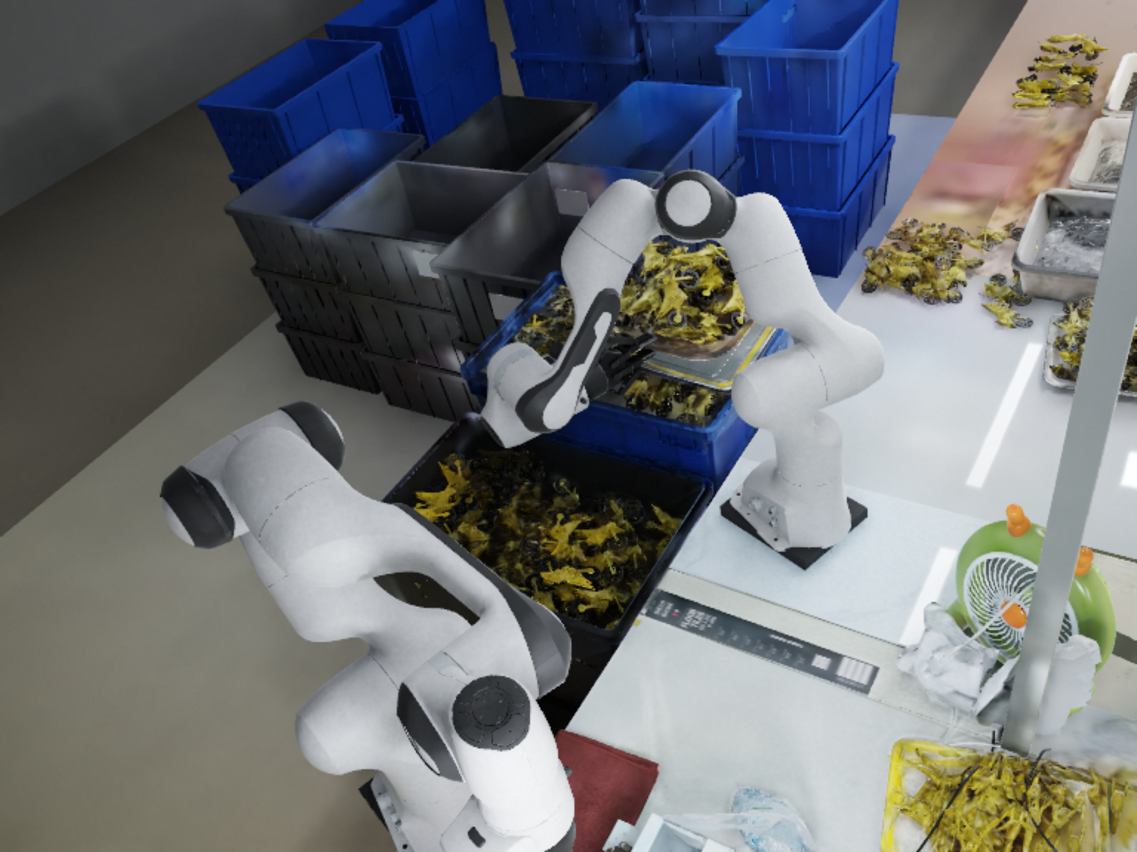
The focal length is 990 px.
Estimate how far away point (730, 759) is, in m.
1.485
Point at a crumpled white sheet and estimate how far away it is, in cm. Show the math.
Location: (960, 692)
Endpoints: (940, 705), (979, 643)
Size in the image = √((979 - 940)² + (705 - 643)²) = 73 px
Real size ≈ 10.9 cm
Depth = focal length · real size / size in the image = 990 · 10.9 / 73 = 147.8 cm
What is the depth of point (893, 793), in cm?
139.0
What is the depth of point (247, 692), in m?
2.672
